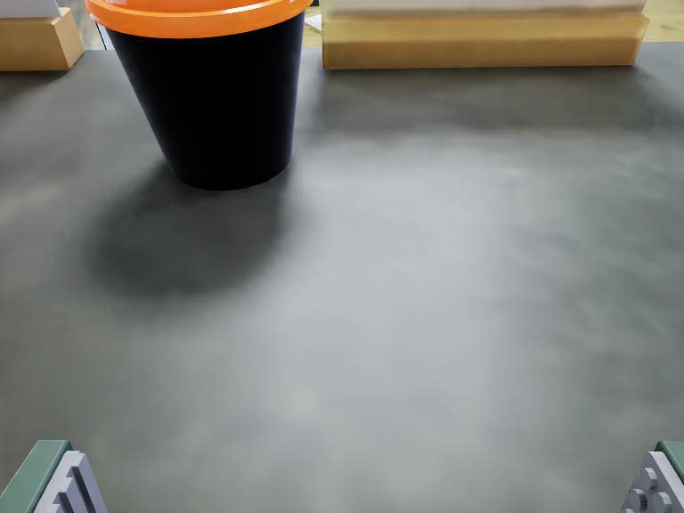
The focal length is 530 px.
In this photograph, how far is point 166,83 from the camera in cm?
21.0

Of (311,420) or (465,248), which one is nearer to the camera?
(311,420)

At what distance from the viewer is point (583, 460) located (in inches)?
6.14

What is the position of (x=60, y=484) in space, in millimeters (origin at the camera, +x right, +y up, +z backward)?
(-40, -33, -76)

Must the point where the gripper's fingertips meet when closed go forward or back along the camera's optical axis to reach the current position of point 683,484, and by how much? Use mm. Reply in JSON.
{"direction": "back", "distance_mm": 22}

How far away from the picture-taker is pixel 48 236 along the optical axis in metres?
0.230

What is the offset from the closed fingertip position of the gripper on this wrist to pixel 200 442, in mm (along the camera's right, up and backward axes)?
(-46, -24, -63)

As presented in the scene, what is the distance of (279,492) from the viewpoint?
0.491 feet

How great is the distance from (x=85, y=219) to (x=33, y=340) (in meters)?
0.068

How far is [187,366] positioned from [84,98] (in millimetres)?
222

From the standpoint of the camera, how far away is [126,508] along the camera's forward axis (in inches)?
5.77

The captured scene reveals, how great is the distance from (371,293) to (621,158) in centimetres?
16.2

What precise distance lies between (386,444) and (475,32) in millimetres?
276

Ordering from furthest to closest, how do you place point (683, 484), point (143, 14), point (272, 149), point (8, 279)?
point (272, 149) → point (8, 279) → point (143, 14) → point (683, 484)

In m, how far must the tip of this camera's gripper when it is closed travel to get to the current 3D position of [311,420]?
0.071

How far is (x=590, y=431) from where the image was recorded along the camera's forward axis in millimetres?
163

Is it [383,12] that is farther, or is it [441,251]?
[383,12]

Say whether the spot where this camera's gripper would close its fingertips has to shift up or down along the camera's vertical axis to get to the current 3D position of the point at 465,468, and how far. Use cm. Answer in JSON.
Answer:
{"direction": "down", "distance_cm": 2.9}

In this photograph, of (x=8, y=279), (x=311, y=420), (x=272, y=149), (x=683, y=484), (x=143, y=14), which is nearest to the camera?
(x=683, y=484)

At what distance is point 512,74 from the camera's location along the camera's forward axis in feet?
1.136

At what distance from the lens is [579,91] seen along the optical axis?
1.077 feet

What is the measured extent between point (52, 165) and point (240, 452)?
19.3 cm

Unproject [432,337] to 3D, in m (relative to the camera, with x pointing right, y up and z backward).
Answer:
(0.032, -0.029, -0.189)

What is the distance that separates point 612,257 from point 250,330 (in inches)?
5.85

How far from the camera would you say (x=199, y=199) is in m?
0.249

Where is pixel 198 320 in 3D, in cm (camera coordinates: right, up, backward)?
(-5.3, -2.3, -19.6)

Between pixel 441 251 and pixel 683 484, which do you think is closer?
pixel 683 484
